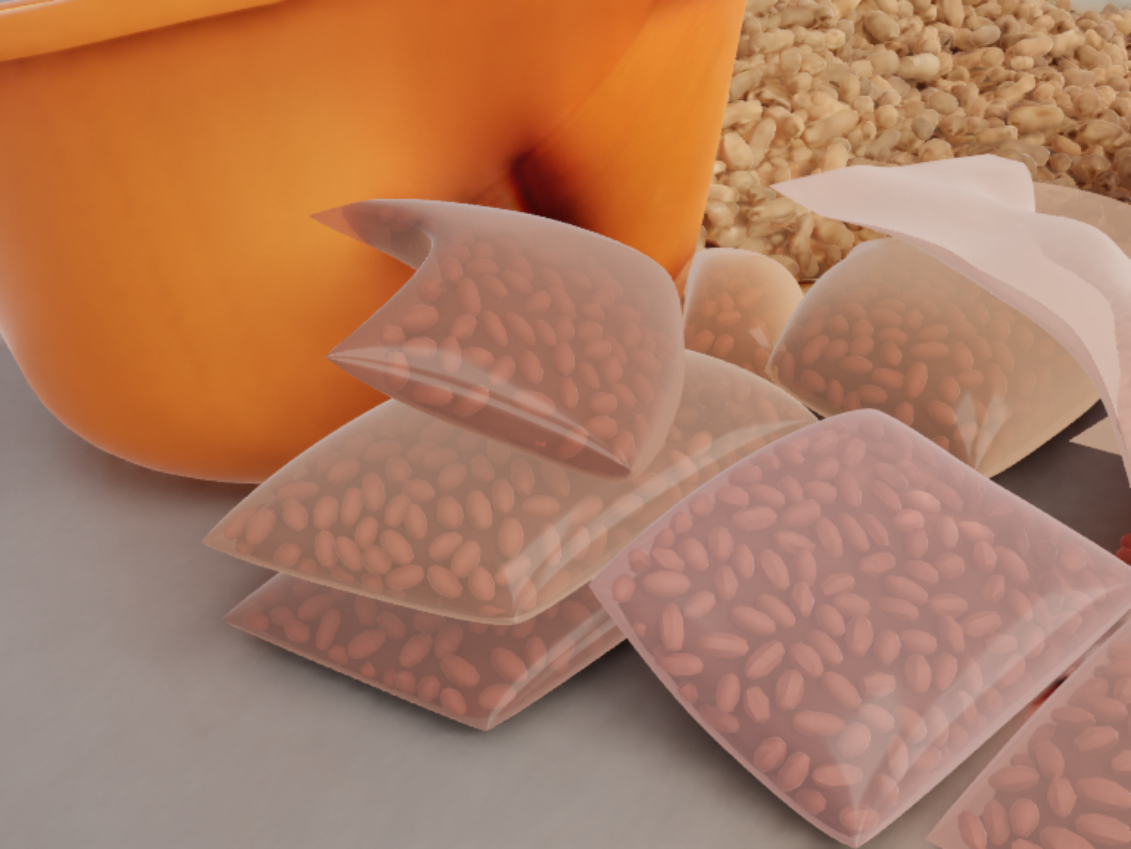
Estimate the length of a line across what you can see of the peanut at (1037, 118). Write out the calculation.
True size ≈ 3.3 cm
Opposite edges: (1007, 121), (1062, 116)
Size in the image = √((1062 - 1007)² + (121 - 116)²) = 55 px
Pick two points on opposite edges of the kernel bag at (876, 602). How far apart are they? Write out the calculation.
True size ≈ 11.7 cm
Opposite edges: (746, 456), (993, 733)
Size in the image = √((993 - 746)² + (733 - 456)²) = 371 px
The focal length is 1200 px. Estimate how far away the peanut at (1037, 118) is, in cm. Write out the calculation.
Distance from the camera = focal length · true size / size in the image = 1200 · 3.3 / 55 = 72.0 cm
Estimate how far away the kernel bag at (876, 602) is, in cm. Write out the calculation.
Distance from the camera = focal length · true size / size in the image = 1200 · 11.7 / 371 = 37.8 cm
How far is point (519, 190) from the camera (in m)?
0.476
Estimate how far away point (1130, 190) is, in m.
0.701
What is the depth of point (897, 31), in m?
0.883
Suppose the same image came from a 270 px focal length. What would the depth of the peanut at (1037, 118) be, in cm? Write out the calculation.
Distance from the camera = focal length · true size / size in the image = 270 · 3.3 / 55 = 16.2 cm
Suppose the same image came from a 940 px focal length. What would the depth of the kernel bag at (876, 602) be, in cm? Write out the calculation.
Distance from the camera = focal length · true size / size in the image = 940 · 11.7 / 371 = 29.6 cm
